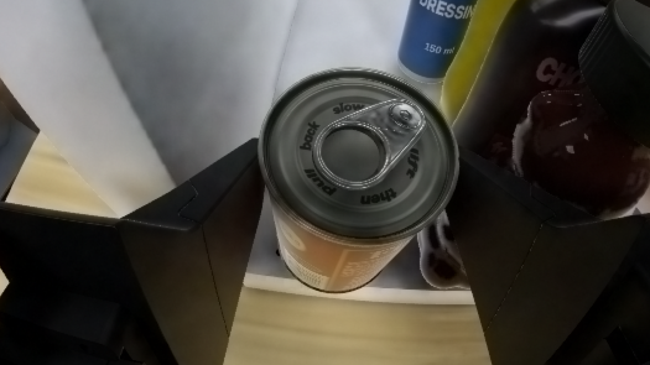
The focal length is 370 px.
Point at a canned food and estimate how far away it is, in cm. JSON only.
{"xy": [384, 160], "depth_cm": 9.7}
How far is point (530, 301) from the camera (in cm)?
6.1
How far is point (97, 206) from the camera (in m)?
0.22
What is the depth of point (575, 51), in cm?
9.4
